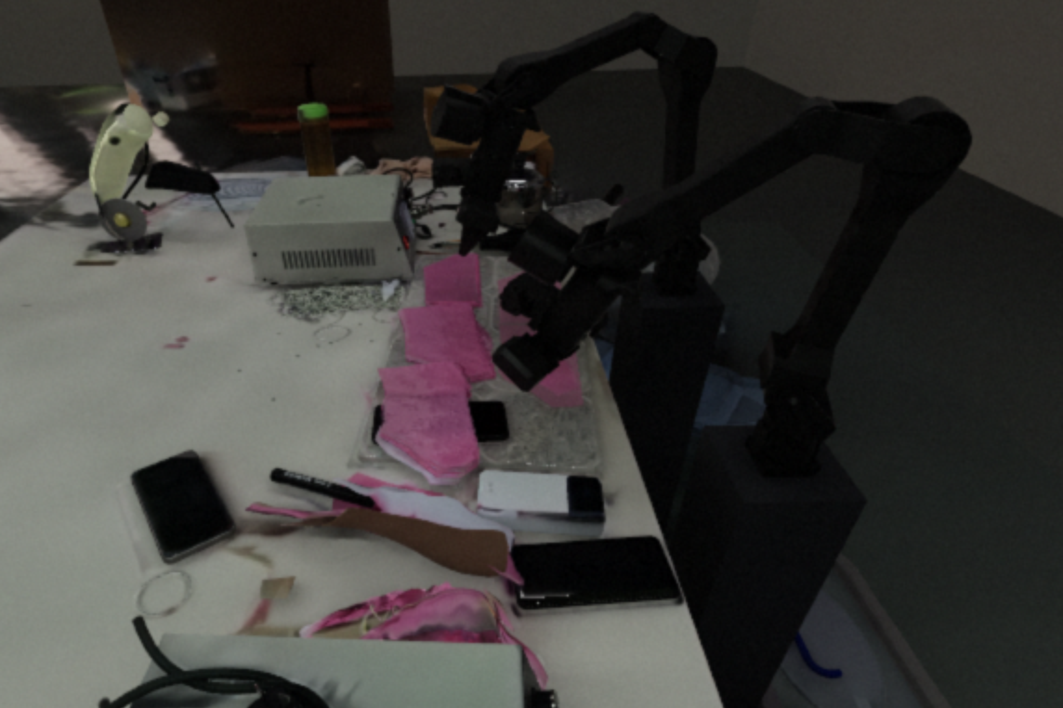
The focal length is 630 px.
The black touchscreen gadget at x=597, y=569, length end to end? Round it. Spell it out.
fifteen centimetres
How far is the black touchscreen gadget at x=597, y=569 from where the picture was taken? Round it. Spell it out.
sixty-three centimetres
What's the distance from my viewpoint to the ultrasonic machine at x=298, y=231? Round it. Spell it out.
one hundred eleven centimetres
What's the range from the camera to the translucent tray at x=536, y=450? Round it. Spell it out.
seventy-eight centimetres
